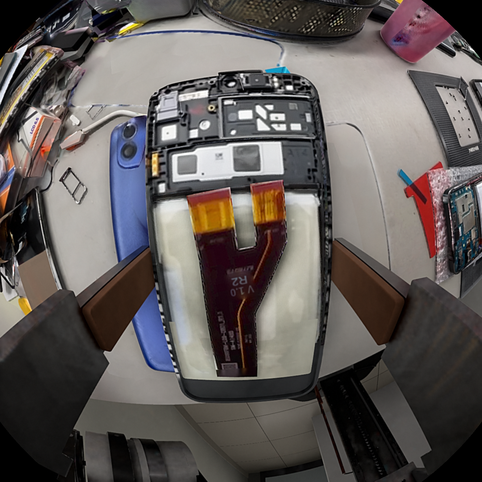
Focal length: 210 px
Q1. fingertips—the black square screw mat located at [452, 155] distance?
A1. It's 8 inches.

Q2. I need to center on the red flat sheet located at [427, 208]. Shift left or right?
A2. Should be right.

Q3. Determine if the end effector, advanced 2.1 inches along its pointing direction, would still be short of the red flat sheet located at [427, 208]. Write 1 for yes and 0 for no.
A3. 0

